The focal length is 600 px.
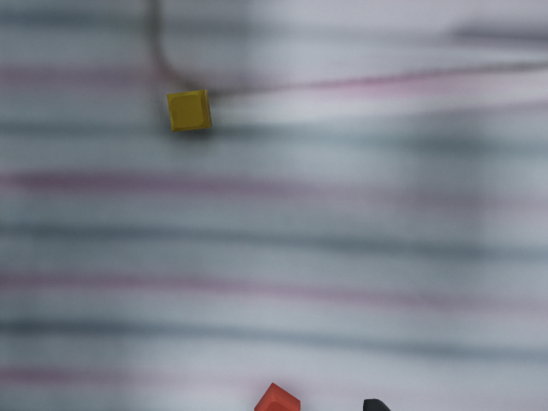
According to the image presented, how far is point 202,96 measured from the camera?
15.4 centimetres

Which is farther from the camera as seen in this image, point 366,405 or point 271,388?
point 271,388

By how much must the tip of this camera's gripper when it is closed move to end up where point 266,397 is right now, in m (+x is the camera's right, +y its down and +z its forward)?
(-0.005, 0.013, 0.061)

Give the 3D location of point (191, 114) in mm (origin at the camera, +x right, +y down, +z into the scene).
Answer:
(-21, -23, 154)

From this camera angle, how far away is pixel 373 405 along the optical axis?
10.3 centimetres

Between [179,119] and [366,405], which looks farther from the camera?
[179,119]

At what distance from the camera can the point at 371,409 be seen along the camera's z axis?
10.1 centimetres

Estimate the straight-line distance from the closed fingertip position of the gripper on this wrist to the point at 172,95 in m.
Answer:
0.087

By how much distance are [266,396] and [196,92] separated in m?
0.088

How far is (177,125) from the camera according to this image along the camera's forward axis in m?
0.154

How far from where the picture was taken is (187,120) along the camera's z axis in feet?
0.505

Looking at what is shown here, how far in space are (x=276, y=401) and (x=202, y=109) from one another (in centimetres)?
8.4

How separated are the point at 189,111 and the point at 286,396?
3.38 inches

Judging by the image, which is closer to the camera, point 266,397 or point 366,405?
point 366,405

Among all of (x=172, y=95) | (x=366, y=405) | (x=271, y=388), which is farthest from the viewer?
(x=271, y=388)

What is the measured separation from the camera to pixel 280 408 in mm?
170

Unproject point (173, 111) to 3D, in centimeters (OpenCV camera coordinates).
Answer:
(-2.6, -2.4, 15.4)

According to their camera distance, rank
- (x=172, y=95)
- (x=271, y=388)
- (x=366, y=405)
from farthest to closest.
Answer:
(x=271, y=388), (x=172, y=95), (x=366, y=405)

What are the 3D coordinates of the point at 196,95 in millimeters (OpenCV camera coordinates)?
(-20, -28, 153)

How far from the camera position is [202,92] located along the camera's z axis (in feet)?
0.504

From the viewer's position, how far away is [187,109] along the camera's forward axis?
15.3 cm

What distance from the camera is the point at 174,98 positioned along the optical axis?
153mm
